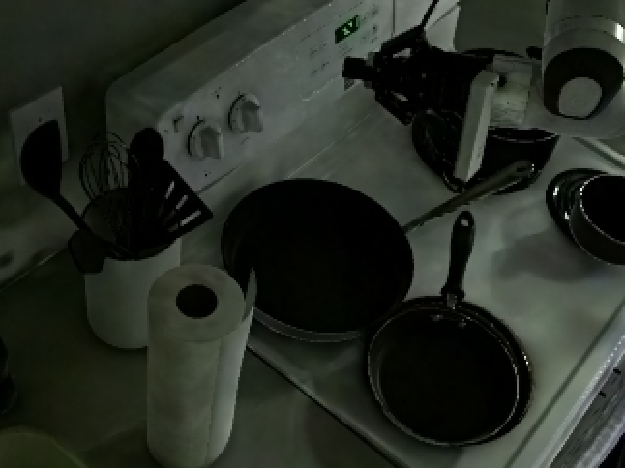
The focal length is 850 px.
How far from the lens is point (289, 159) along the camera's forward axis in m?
1.308

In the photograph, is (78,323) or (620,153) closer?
(78,323)

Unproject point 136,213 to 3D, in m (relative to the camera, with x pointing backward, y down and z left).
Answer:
(-1.033, -0.024, 0.211)

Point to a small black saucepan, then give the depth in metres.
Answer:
(616, 217), 1.380 metres

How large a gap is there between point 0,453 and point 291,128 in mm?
568

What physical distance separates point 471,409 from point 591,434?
23.6 cm

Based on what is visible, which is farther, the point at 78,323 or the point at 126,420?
the point at 78,323

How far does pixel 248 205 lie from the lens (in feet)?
4.016

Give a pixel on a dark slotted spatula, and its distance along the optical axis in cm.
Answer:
(192,204), 90.7 cm

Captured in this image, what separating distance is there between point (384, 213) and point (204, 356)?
50.7 centimetres

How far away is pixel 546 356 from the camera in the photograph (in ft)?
3.927

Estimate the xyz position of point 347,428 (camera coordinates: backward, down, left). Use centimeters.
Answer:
(-107.8, 24.9, -4.5)

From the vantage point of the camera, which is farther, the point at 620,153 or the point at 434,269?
the point at 620,153

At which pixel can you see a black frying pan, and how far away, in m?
(349, 281), 1.211 m

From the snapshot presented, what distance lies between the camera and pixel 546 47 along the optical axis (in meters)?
0.959

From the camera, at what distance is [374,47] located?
4.300 feet

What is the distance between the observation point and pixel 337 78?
125.8cm

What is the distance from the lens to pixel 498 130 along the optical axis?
1455 millimetres

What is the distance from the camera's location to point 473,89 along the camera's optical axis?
0.958 m

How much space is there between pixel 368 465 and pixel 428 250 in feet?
1.237

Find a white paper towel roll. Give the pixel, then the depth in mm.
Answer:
[204, 320], 803 mm

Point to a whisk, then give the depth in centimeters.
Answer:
(117, 234), 103.2 centimeters
